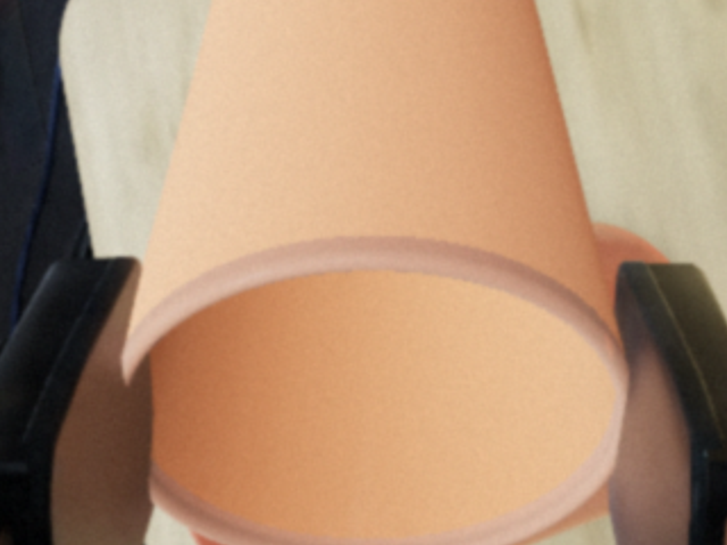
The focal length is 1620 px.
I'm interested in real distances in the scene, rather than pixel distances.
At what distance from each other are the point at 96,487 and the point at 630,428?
39 mm

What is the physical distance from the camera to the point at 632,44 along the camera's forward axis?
0.318m

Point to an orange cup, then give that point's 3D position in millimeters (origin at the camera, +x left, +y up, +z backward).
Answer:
(455, 400), at (-8, -12, -148)

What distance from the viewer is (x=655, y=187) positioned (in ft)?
1.036

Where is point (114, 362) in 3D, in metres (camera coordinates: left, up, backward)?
(0.018, -0.006, -0.116)

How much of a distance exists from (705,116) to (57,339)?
0.215 m

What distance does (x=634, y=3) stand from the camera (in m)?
0.317

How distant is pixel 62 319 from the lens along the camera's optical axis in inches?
4.51

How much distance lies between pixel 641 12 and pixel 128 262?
211 mm

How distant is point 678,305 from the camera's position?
116 mm

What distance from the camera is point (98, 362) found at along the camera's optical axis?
110mm

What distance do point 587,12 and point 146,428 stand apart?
21.6 centimetres

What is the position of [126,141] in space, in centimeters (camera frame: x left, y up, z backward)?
(6.6, 3.6, -45.2)

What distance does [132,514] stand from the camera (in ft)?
0.405

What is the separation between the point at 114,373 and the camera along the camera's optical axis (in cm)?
11.6
